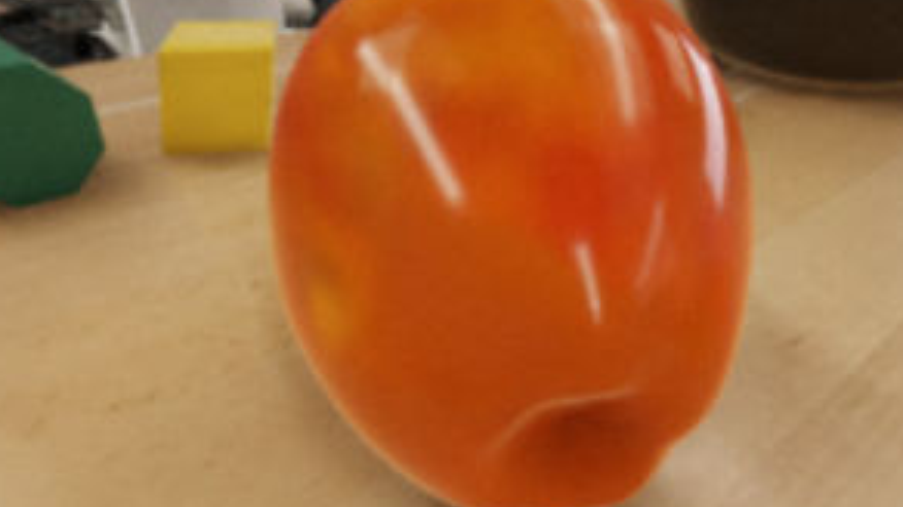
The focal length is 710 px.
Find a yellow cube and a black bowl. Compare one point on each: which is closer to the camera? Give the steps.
Yellow cube: at (221, 72), depth ≈ 21.7 cm
Black bowl: at (771, 13), depth ≈ 29.1 cm
Comparison: 21.7 < 29.1
Answer: yellow cube
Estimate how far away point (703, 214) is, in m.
0.087
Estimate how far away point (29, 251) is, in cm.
17.5
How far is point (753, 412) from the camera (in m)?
0.135
